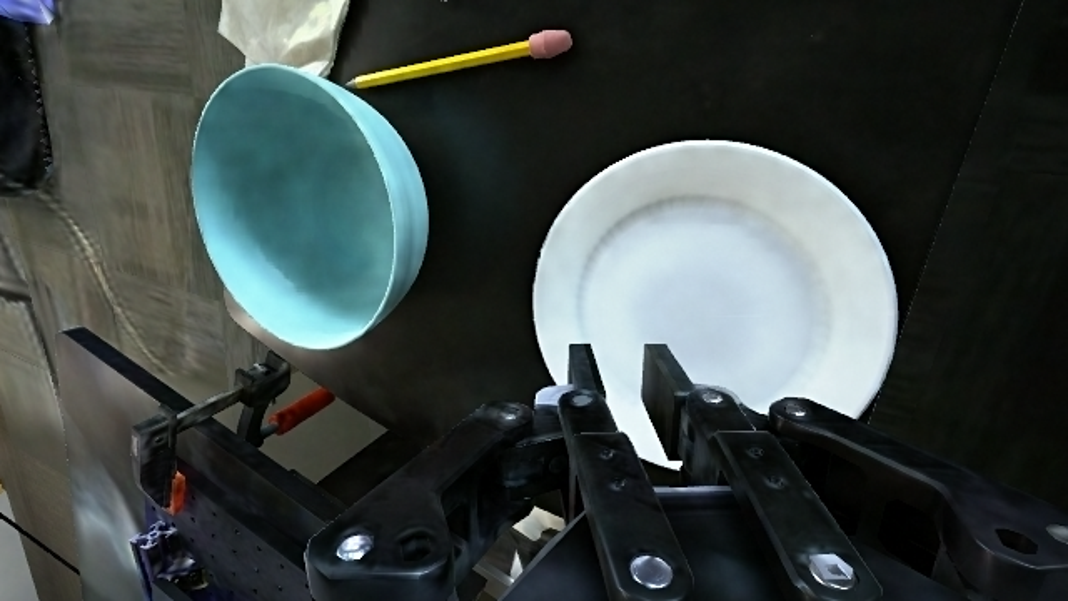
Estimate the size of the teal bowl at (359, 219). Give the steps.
Real size: about 17.4 cm
Edges: (205, 105), (400, 300)
Size in pixels = sqrt((400 - 205)^2 + (300 - 105)^2) = 276 px
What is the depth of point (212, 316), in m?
1.640
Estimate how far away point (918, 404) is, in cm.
87.0
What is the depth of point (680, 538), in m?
0.085
